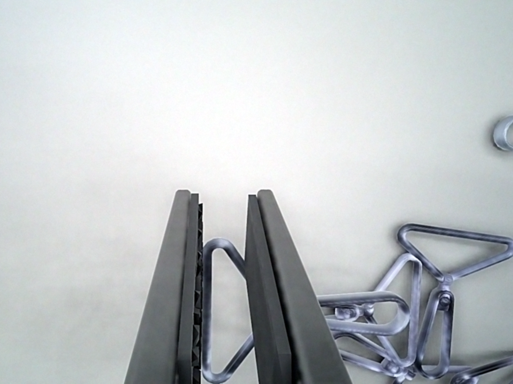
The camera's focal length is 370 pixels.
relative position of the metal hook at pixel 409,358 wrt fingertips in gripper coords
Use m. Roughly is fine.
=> right by 0.08 m / down by 0.08 m / forward by 0.01 m
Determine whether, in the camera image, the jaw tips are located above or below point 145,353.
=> above
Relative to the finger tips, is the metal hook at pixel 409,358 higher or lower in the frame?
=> lower
